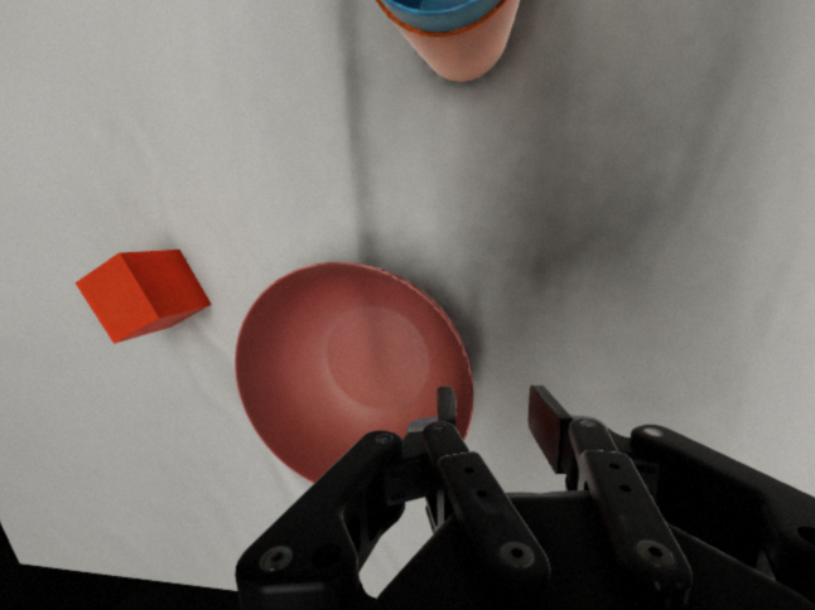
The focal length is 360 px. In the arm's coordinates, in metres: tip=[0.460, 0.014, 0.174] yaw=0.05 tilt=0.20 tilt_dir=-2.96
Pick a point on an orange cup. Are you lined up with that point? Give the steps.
Orange cup: pixel (483, 42)
Spot straight below the gripper: (495, 335)
Offset right in the picture ≈ -0.008 m
Offset up in the picture ≈ 0.170 m
Picture right, in the arm's axes = (cos(yaw), sin(yaw)) = (cos(0.05), sin(0.05)) = (0.999, 0.050)
Picture up, in the arm's axes = (-sin(yaw), cos(yaw)) = (-0.050, 0.999)
Move = offset right × picture right + offset up × picture up = -0.008 × (0.999, 0.050) + 0.170 × (-0.050, 0.999) = (-0.016, 0.169) m
New position = tip + move = (0.460, 0.014) + (-0.016, 0.169) = (0.444, 0.183) m
Length of the move = √((-0.016)² + 0.169²) = 0.170 m
Lined up (within 0.02 m)? 0.170 ≥ 0.02, so no
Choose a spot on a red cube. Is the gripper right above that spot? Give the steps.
Red cube: pixel (144, 308)
Spot straight below the gripper: (495, 335)
Offset right in the picture ≈ -0.262 m
Offset up in the picture ≈ 0.029 m
Picture right, in the arm's axes = (cos(yaw), sin(yaw)) = (cos(0.05), sin(0.05)) = (0.999, 0.050)
Picture up, in the arm's axes = (-sin(yaw), cos(yaw)) = (-0.050, 0.999)
Move = offset right × picture right + offset up × picture up = -0.262 × (0.999, 0.050) + 0.029 × (-0.050, 0.999) = (-0.263, 0.016) m
New position = tip + move = (0.460, 0.014) + (-0.263, 0.016) = (0.197, 0.030) m
Length of the move = √((-0.263)² + 0.016²) = 0.263 m
Lined up (within 0.02 m)? 0.263 ≥ 0.02, so no
